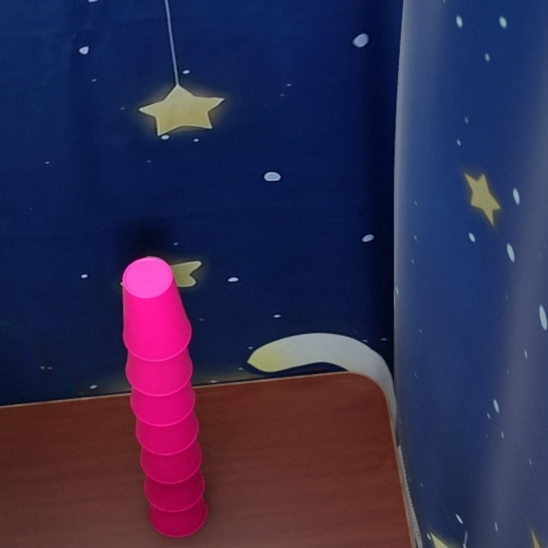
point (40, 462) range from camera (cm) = 182
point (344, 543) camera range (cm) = 176
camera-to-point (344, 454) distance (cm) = 182
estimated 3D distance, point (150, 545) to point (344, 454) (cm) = 22
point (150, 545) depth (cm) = 176
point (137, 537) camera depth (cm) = 177
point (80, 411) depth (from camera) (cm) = 186
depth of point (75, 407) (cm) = 186
